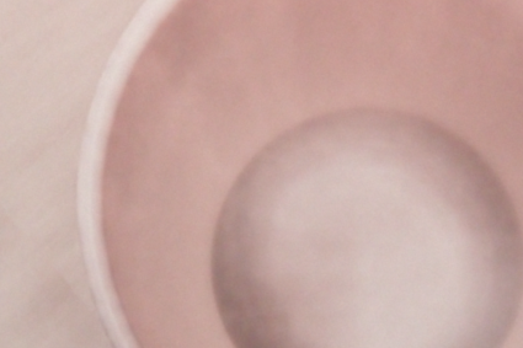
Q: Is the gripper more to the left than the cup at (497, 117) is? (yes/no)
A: yes
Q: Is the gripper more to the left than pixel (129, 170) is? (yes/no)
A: no
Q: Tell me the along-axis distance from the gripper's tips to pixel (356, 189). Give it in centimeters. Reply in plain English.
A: Moving straight along its axis, the tool tip reaches the level of pixel (356, 189) after 7.8 centimeters.
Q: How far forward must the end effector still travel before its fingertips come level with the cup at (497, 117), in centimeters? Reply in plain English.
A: The remaining forward travel before the fingers are even with the cup at (497, 117) is 6.0 centimeters.
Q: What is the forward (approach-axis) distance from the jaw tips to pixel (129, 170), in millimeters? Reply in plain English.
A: Along the tool axis, pixel (129, 170) sits beyond the tool tip by 12 millimeters.
